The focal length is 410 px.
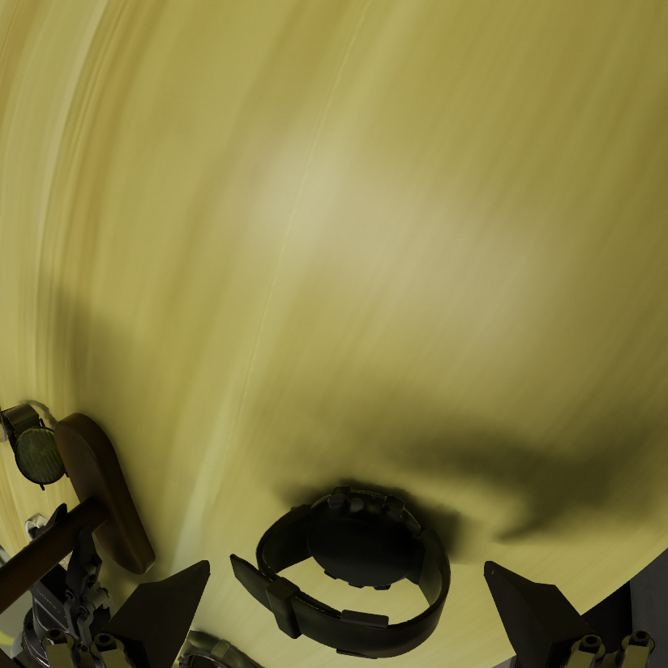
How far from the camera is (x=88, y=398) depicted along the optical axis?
0.200 metres

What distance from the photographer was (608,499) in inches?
4.71

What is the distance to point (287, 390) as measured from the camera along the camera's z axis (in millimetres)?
149

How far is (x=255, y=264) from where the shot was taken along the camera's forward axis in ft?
0.451

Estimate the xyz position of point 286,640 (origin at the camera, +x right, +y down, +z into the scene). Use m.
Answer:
(-0.034, 0.207, 0.219)

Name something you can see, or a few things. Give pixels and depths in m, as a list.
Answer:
- dark watch [23,422]: 0.208 m
- watch stand [134,550]: 0.214 m

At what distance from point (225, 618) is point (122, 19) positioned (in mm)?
359

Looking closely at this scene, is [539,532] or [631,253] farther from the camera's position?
[539,532]

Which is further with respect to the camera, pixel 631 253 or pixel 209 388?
pixel 209 388

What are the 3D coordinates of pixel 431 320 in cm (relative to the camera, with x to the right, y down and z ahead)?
(3.0, -0.4, 12.3)

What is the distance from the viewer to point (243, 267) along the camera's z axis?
0.139 m

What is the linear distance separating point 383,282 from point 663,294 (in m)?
0.090

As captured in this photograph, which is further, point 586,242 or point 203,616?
point 203,616

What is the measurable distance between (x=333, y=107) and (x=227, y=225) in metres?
0.055

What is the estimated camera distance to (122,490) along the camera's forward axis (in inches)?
8.17

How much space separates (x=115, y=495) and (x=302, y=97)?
22.4 cm

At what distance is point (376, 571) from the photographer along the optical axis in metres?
0.145

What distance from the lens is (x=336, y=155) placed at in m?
0.117
